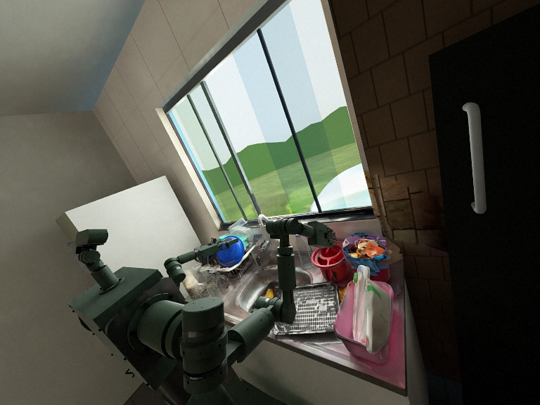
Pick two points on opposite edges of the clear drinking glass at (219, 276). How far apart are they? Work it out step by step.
Actual size: about 17.6 cm
Edges: (214, 266), (227, 292)
Apparent size = sqrt((227 - 214)^2 + (292 - 266)^2) = 29 px
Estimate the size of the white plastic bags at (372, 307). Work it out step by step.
Actual size: about 19.6 cm
Edges: (371, 352), (374, 282)
Apparent size = sqrt((374 - 371)^2 + (352 - 282)^2) = 70 px
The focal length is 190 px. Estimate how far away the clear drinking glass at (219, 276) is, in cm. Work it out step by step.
Depth = focal length * actual size / apparent size = 190 * 17.6 / 29 = 115.3 cm
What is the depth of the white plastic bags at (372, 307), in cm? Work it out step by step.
Depth = focal length * actual size / apparent size = 190 * 19.6 / 70 = 53.2 cm
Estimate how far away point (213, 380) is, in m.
0.373
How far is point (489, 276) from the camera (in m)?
0.488
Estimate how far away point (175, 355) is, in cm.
40.6
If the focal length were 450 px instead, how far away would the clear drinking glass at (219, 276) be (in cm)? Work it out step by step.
Depth = focal length * actual size / apparent size = 450 * 17.6 / 29 = 273.1 cm
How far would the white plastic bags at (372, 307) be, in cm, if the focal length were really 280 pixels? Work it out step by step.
Depth = focal length * actual size / apparent size = 280 * 19.6 / 70 = 78.4 cm
